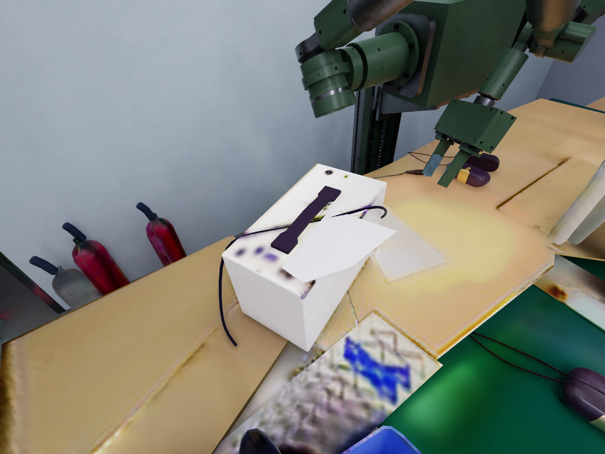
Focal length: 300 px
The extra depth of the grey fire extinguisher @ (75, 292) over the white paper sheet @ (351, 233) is 790 millimetres.
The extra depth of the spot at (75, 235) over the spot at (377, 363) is 760 millimetres.
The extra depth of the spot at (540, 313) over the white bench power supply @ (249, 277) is 159 millimetres.
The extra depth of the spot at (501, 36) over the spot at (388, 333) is 260 millimetres.
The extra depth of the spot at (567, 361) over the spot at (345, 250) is 97 millimetres.
